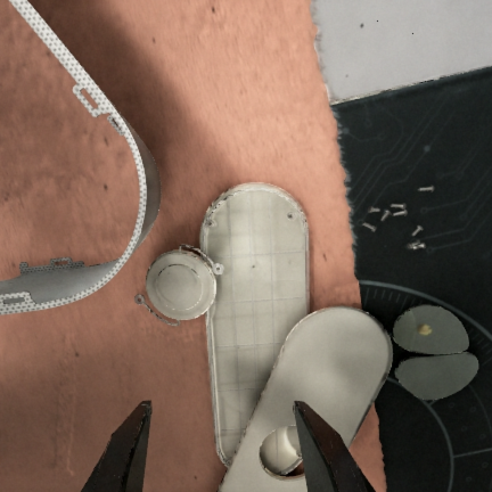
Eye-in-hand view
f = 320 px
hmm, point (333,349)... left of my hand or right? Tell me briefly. It's right for point (333,349).
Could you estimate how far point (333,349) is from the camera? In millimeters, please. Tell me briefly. It's 165 millimeters away.
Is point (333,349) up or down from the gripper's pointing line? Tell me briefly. Shift down.
